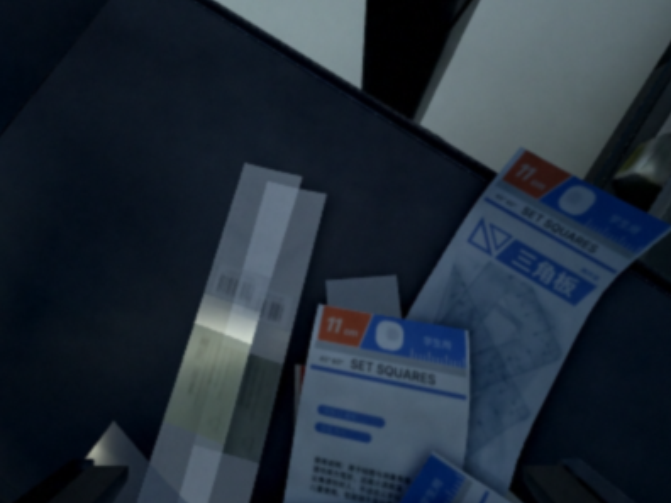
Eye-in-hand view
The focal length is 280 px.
> With pixel (449, 480) as zero, what's the depth of pixel (287, 75)? I need it in cm.
About 3.6 centimetres.
> what is distance between pixel (287, 75) and pixel (522, 251)
I need it in cm.
Approximately 17.0 centimetres.
> Is the separation between pixel (522, 251) and the camera under 7 centimetres? (Y/N)
N
> So how far away from us is pixel (305, 380) in this picture? I need it in cm.
Estimated at 13.7 centimetres.
> What distance is there between pixel (649, 287) and pixel (449, 480)? I need it in cm.
It's about 14.1 centimetres.
> Estimate the camera's range to pixel (571, 290). I need it in cm.
That's 14.4 centimetres.
> What's the camera's distance to pixel (649, 287)? I need it in cm.
14.6 centimetres from the camera.
